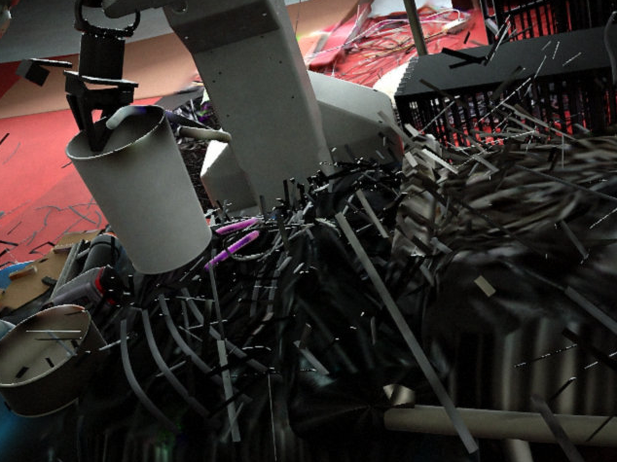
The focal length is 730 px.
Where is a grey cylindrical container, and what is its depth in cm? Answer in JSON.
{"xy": [156, 170], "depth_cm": 92.4}
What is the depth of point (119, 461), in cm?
76.6
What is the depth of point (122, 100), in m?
0.961
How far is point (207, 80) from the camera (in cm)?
141.3
